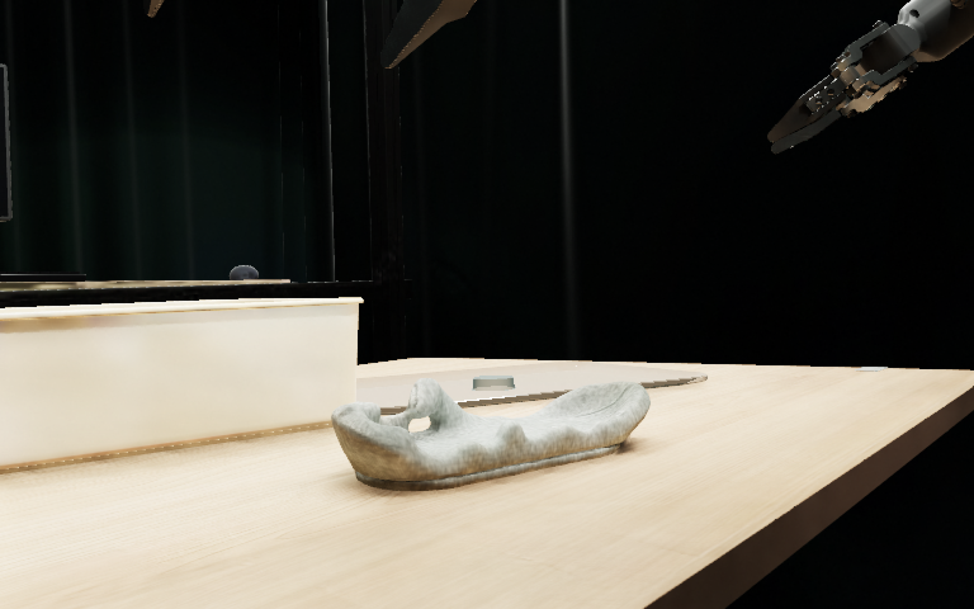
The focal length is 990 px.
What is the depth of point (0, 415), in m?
0.47
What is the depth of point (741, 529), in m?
0.33
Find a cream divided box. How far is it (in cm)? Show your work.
Pixel: (237, 364)
Edges: (178, 301), (183, 449)
Apparent size = sqrt((183 - 178)**2 + (449 - 301)**2) = 148 px
Physical size ~ 8.1 cm
Depth = focal length * physical size / apparent size = 990 * 8.1 / 148 = 54.2 cm
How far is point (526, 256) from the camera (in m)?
2.25
